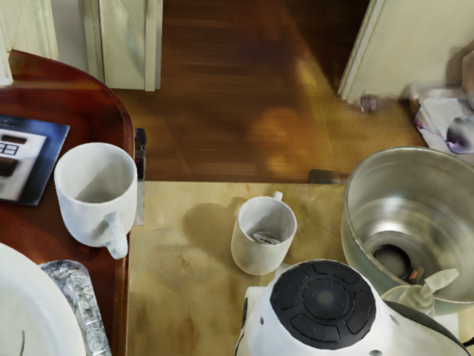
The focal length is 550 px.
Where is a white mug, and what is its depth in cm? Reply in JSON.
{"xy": [98, 220], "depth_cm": 56.0}
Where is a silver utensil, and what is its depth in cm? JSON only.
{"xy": [258, 236], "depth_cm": 81.3}
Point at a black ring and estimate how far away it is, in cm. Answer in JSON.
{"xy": [406, 259], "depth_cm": 85.3}
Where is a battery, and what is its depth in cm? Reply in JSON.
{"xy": [417, 273], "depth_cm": 82.9}
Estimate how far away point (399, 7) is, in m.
2.121
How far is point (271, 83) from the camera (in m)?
2.468
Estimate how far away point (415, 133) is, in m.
2.393
